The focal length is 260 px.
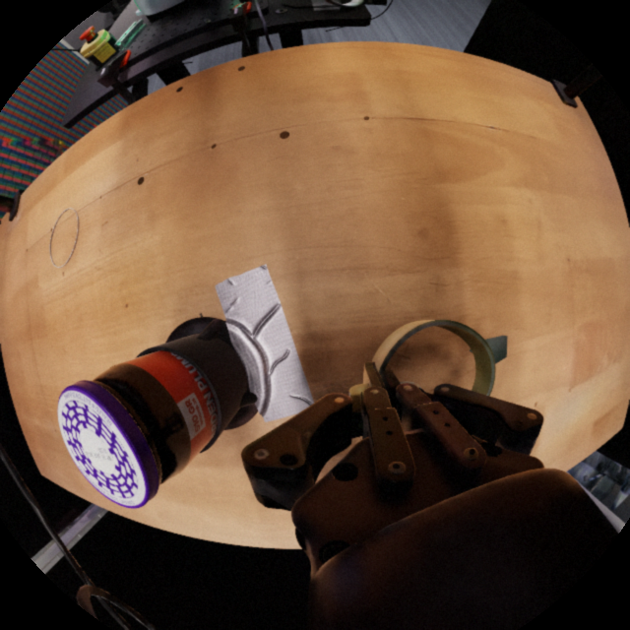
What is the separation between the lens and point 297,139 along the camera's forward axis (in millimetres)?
194

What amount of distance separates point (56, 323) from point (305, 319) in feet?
1.126

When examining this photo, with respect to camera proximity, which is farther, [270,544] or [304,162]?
[270,544]

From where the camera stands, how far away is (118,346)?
0.217 metres

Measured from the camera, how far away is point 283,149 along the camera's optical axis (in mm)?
195

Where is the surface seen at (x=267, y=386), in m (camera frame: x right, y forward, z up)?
(-0.039, 0.205, -0.059)

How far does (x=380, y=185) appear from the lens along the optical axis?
192mm

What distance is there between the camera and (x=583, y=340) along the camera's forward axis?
0.606ft

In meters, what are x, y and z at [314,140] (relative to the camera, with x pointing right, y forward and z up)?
(0.000, 0.193, 0.155)

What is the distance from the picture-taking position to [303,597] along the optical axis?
255 millimetres

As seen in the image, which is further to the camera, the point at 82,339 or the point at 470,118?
the point at 82,339

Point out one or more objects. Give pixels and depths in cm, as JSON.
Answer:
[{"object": "black holder", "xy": [261, 372], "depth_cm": 20.2}, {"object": "tape roll", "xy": [493, 346], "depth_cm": 15.6}, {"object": "dark jar", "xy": [186, 415], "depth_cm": 11.2}]

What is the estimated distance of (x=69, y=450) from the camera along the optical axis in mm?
77

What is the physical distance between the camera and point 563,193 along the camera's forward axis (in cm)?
17.6

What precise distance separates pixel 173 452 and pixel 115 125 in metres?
0.390

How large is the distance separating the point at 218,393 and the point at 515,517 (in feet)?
0.498

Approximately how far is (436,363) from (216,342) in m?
0.180

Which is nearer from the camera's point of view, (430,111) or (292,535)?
(430,111)
